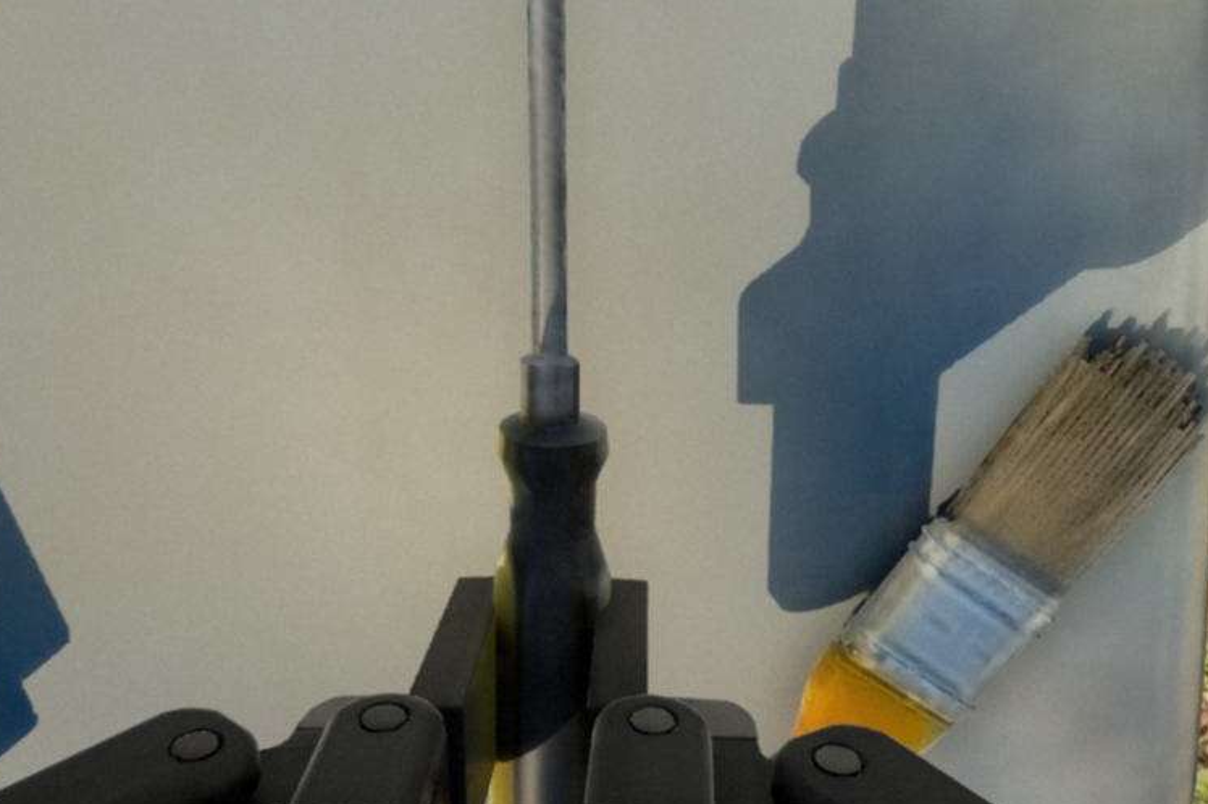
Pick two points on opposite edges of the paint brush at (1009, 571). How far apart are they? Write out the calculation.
Real size ≈ 2.5 cm
Edges: (942, 515), (1057, 610)
Size in the image = sqrt((1057 - 942)^2 + (610 - 515)^2) = 149 px
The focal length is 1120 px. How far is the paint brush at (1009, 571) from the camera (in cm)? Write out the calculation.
Distance = focal length * real size / size in the image = 1120 * 2.5 / 149 = 18.8 cm
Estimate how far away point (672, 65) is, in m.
0.184
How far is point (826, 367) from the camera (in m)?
0.197
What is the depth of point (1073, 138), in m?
0.184
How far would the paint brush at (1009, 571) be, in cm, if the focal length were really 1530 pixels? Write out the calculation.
Distance = focal length * real size / size in the image = 1530 * 2.5 / 149 = 25.7 cm
